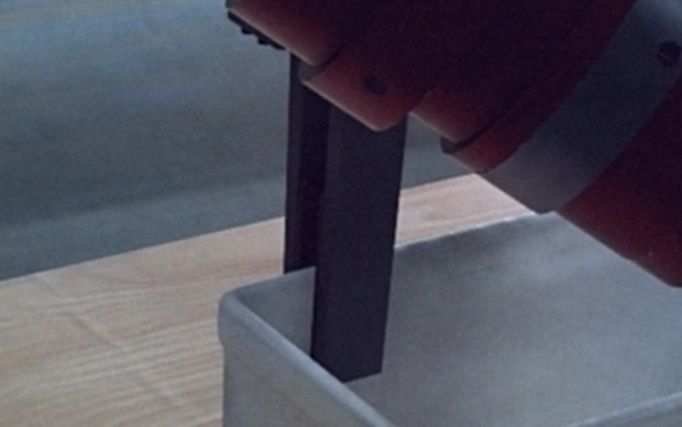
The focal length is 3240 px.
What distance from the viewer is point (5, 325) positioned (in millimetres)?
1096

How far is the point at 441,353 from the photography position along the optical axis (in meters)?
0.90

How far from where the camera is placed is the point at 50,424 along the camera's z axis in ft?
3.40

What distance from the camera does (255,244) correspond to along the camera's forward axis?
1164mm

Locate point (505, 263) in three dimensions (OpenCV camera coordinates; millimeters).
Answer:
(46, 14, 904)

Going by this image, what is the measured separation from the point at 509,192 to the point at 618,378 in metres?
0.40

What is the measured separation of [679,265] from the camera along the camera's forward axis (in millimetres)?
547

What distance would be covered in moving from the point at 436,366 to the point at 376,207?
0.231 feet

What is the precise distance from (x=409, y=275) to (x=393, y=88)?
355 millimetres

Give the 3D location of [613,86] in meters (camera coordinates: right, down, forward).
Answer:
(0.044, -0.021, 0.524)

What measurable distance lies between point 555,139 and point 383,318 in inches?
13.48

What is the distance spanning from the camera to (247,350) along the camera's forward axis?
2.746ft

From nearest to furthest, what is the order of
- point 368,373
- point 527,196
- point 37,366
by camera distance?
point 527,196
point 368,373
point 37,366

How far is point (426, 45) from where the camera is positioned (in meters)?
0.52

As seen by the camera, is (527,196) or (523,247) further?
(523,247)

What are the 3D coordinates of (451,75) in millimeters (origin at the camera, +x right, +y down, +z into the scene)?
(18, -23, 531)

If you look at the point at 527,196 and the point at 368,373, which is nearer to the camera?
the point at 527,196

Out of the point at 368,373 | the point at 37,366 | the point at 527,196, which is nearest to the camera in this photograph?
the point at 527,196

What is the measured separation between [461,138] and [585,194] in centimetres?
2.3

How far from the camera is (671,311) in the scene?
951mm

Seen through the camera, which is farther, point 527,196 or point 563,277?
point 563,277

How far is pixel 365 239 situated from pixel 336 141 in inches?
1.24

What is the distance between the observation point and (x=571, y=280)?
0.92 m
